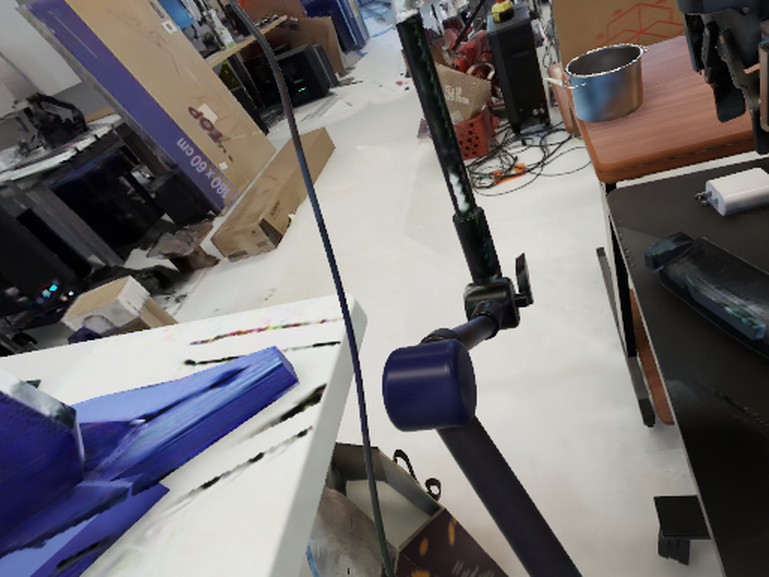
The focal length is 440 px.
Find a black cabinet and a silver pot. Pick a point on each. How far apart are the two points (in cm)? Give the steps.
Black cabinet: pixel (502, 44), depth ≈ 204.4 cm
Silver pot: pixel (615, 80), depth ≈ 55.4 cm
Difference across the image ≈ 69.2 cm
Depth difference = 204.4 - 55.4 = 149.0 cm
Straight-line distance = √(difference across the image² + depth difference²) = √(69.2² + 149.0²) = 164.3 cm
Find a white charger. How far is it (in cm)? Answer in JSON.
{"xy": [745, 194], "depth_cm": 40.5}
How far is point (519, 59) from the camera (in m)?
2.086
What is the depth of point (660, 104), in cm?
58.5
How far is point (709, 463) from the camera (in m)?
0.271
